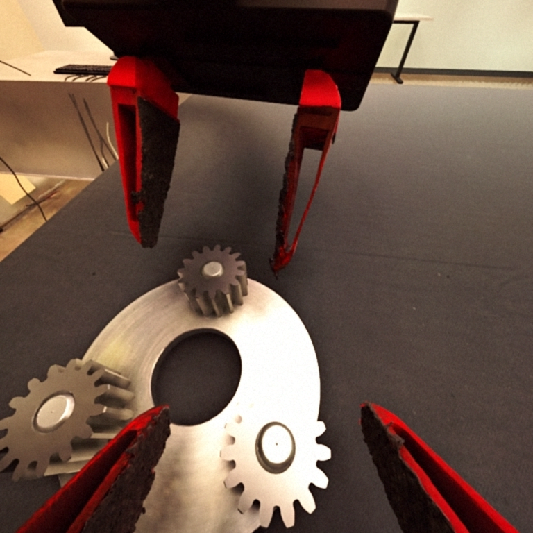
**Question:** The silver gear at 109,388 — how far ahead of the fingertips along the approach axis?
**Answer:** about 2.3 centimeters

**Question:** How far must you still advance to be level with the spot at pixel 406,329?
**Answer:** about 7.5 centimeters

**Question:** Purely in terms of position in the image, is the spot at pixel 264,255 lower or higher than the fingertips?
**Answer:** higher

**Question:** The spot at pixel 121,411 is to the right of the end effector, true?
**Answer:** no

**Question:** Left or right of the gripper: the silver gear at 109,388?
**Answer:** left

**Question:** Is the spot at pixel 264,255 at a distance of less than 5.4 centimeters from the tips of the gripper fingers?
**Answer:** no

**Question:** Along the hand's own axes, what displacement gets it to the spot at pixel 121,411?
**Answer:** left 6.8 centimeters; down 1.6 centimeters; forward 2.6 centimeters

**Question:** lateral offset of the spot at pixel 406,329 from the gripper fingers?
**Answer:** right 9.4 centimeters

